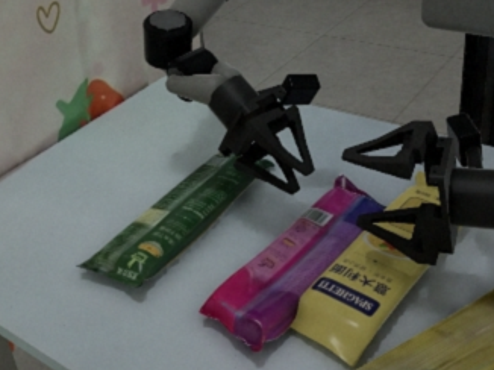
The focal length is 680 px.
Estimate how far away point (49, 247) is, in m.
0.887
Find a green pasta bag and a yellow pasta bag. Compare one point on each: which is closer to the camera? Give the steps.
Green pasta bag: at (161, 238), depth: about 83.5 cm
Yellow pasta bag: at (379, 284), depth: about 72.0 cm
Comparison: 72.0 < 83.5
Answer: yellow pasta bag
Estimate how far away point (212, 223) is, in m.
0.883
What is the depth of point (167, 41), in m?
0.854
